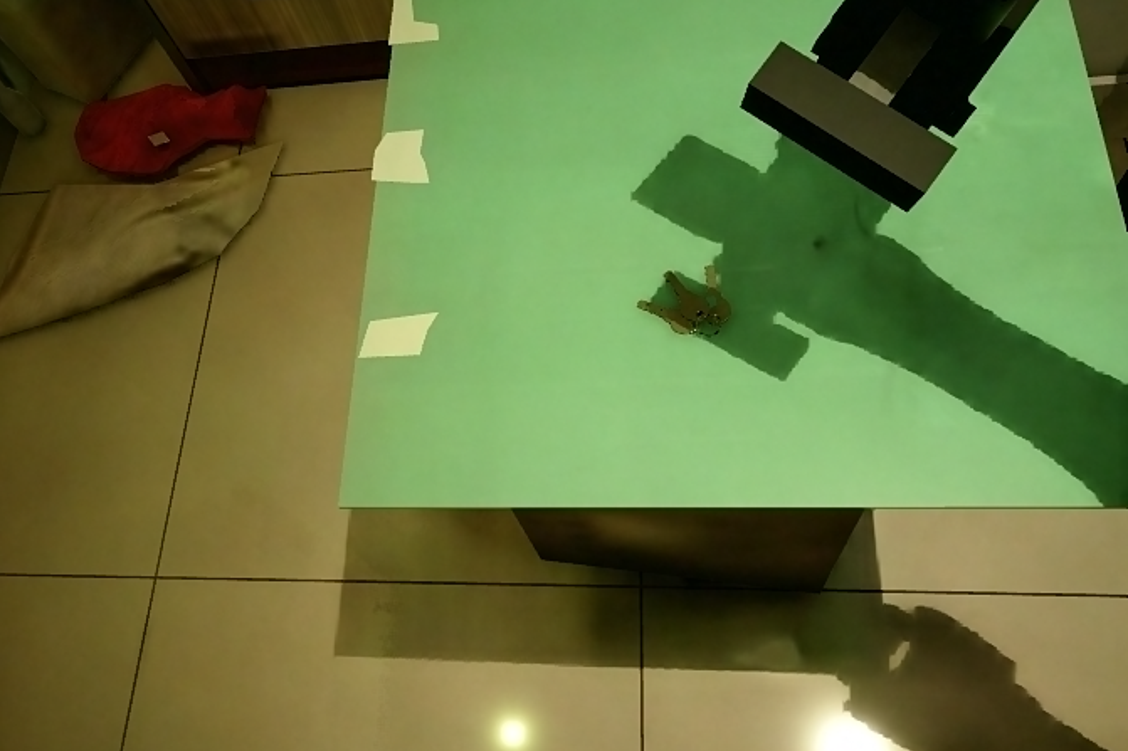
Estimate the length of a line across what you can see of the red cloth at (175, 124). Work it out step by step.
Physical size ≈ 30.0 cm
Edges: (79, 150), (263, 102)
Size in the image = √((263 - 79)² + (150 - 102)²) = 190 px
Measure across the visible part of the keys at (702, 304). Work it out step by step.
Physical size ≈ 4.9 cm
Edges: (665, 280), (727, 320)
Size in the image = √((727 - 665)² + (320 - 280)²) = 74 px
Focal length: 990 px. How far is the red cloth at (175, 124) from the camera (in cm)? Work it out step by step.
Depth = focal length · physical size / size in the image = 990 · 30.0 / 190 = 156.3 cm
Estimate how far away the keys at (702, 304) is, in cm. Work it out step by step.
Depth = focal length · physical size / size in the image = 990 · 4.9 / 74 = 65.6 cm
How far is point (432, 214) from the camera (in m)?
0.721
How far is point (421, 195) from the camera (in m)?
0.730
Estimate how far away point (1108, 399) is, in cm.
56.5
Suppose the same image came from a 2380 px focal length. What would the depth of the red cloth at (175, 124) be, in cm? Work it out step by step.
Depth = focal length · physical size / size in the image = 2380 · 30.0 / 190 = 375.8 cm
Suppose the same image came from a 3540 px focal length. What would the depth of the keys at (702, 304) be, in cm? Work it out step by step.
Depth = focal length · physical size / size in the image = 3540 · 4.9 / 74 = 234.4 cm
